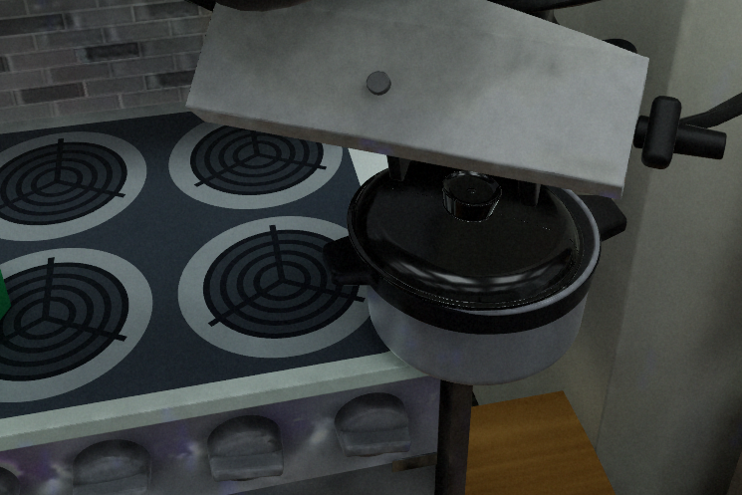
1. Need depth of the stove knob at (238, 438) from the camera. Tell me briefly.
The camera is 0.520 metres from the stove knob at (238, 438).
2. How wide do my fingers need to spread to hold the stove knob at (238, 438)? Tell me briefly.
It measures about 0.041 metres.
